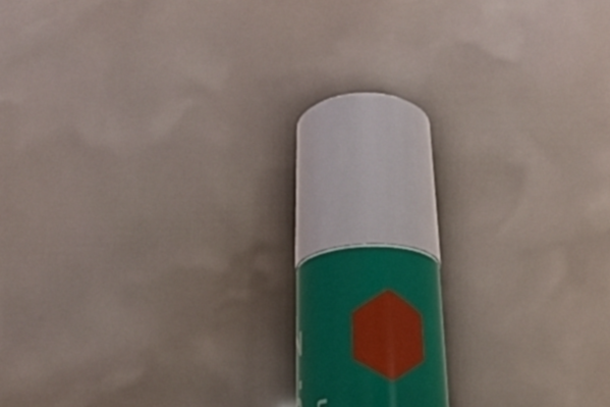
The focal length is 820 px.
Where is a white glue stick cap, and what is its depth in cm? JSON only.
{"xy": [347, 181], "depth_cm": 10.4}
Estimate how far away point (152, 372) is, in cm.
11.7
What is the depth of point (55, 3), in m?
0.14
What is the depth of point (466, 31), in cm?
13.4
